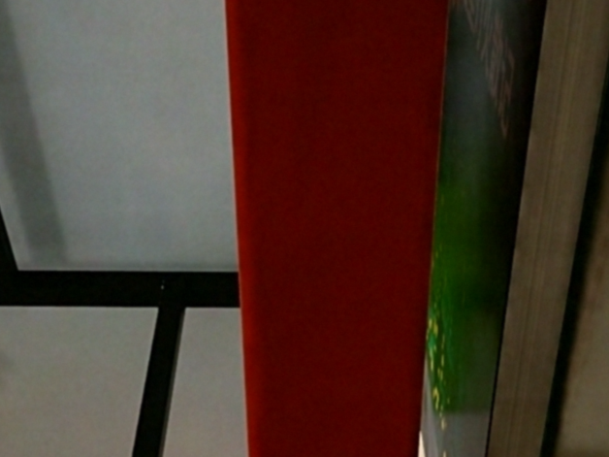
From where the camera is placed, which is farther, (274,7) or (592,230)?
(592,230)

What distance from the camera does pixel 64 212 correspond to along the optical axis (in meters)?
0.787

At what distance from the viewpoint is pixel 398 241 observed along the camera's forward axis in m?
0.115

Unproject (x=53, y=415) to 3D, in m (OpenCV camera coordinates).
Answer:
(-0.240, 0.179, 0.954)

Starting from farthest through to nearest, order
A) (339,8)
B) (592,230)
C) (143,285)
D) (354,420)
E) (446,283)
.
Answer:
(143,285), (446,283), (592,230), (354,420), (339,8)

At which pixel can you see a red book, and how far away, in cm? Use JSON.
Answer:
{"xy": [361, 127], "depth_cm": 10.8}

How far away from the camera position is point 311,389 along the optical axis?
125 mm

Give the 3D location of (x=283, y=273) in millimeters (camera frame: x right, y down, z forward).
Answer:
(-2, 5, 117)

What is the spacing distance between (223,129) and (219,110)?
17mm

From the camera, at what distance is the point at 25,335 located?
88.0 centimetres

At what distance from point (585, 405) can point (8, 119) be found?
2.069 feet

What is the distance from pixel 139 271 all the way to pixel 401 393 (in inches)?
26.65

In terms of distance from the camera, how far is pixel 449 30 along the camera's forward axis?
0.779 ft

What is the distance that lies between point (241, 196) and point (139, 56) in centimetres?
60.1

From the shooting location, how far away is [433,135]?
0.356 ft

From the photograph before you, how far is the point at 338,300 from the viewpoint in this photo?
0.389 feet

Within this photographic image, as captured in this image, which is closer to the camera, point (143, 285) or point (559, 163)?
point (559, 163)

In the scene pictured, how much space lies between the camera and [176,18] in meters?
0.673
